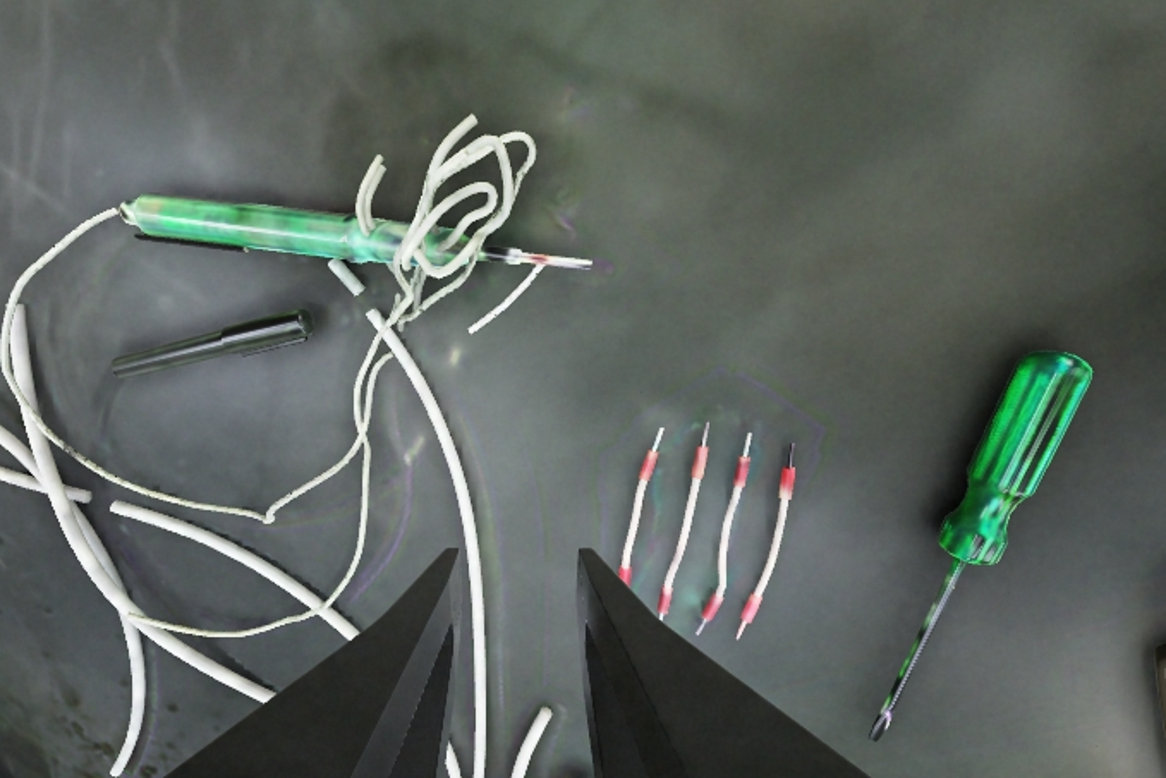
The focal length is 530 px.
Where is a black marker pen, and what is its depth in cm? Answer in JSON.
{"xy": [234, 337], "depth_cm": 17.6}
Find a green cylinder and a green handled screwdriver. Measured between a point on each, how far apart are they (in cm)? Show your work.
Green cylinder: pixel (321, 230), depth ≈ 16.1 cm
Green handled screwdriver: pixel (1034, 419), depth ≈ 14.9 cm
Difference in the image plane ≈ 21.4 cm
Depth difference = 16.1 - 14.9 = 1.2 cm
Straight-line distance = sqrt(difference in the image plane^2 + depth difference^2) = sqrt(21.4^2 + 1.2^2) = 21.4 cm
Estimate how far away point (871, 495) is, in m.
0.175
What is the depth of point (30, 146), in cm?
17.9
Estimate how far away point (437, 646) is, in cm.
8.3
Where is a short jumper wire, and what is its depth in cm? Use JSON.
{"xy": [653, 454], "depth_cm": 17.6}
